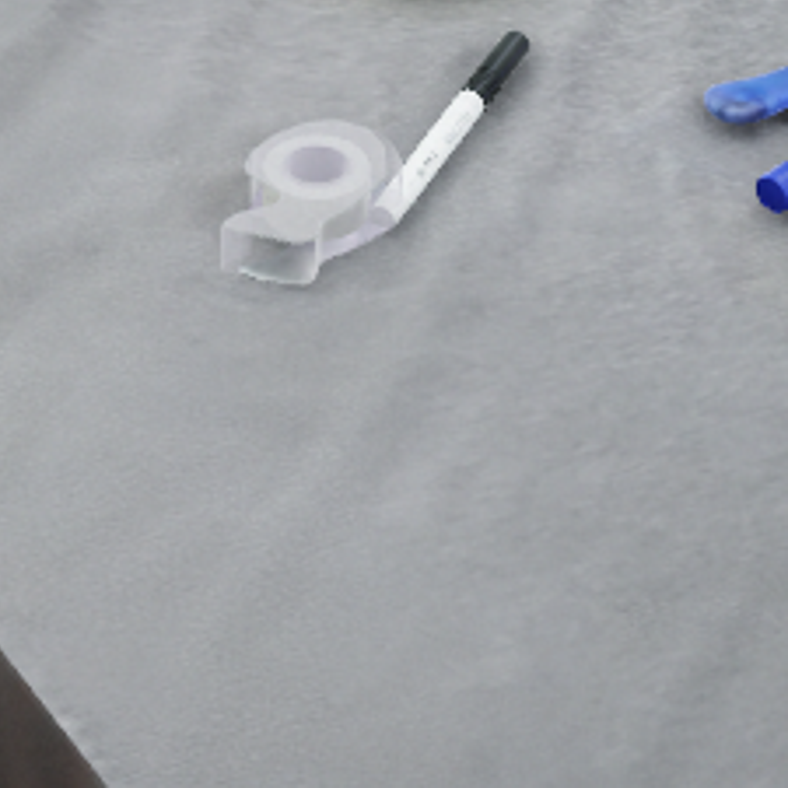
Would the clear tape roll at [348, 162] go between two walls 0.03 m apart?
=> No.
